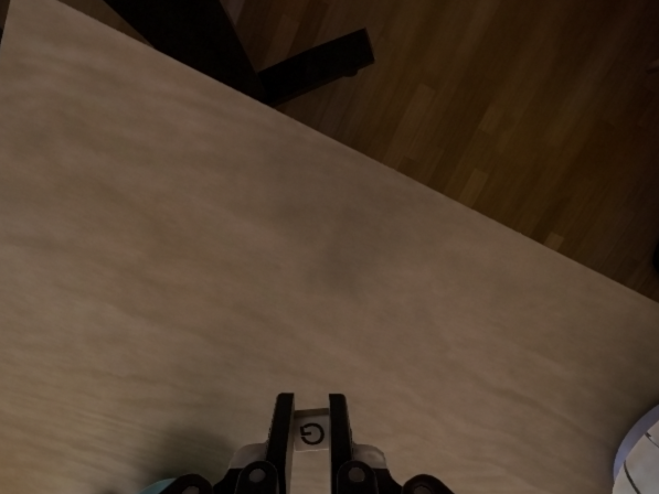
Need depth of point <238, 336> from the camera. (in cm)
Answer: Point <238, 336> sits about 18.9 centimetres away.
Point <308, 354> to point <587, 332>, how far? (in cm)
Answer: About 17.5 centimetres apart.
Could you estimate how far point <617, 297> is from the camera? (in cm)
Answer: Roughly 19.4 centimetres.
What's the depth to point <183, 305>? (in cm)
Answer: Depth: 18.5 centimetres.
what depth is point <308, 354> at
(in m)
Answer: 0.193 metres from the camera.
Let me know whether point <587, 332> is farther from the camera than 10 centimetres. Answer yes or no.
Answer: yes
